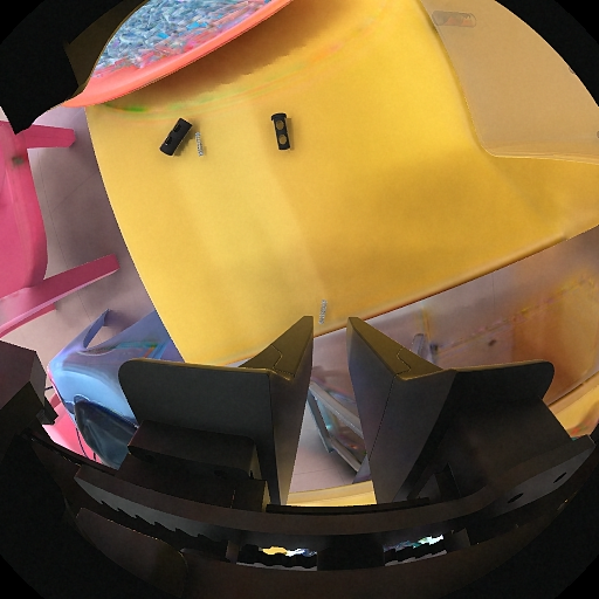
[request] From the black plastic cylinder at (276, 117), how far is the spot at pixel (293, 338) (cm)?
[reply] 9.3 cm
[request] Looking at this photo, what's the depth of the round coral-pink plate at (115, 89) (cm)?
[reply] 7.7 cm
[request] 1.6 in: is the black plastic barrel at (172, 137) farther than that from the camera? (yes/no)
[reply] yes
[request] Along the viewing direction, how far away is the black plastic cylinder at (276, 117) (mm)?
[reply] 99 mm
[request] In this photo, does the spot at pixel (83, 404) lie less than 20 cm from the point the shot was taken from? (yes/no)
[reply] no
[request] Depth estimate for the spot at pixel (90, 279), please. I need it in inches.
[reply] 20.9 in
